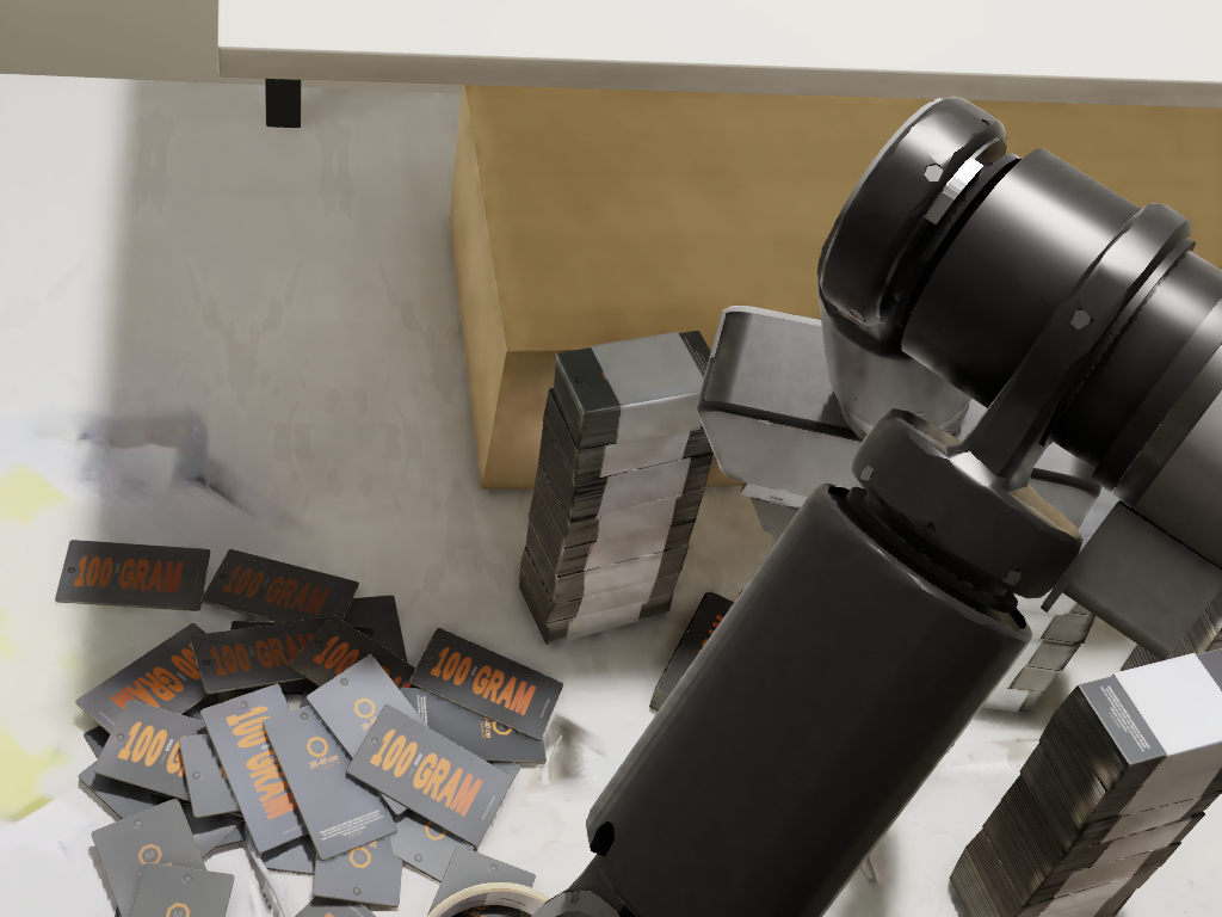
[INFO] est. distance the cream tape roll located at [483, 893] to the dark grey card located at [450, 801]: 6.7 cm
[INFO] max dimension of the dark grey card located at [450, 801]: 9.0 cm
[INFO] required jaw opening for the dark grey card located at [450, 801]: 4.9 cm
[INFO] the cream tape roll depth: 84.2 cm
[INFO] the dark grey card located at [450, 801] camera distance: 88.9 cm
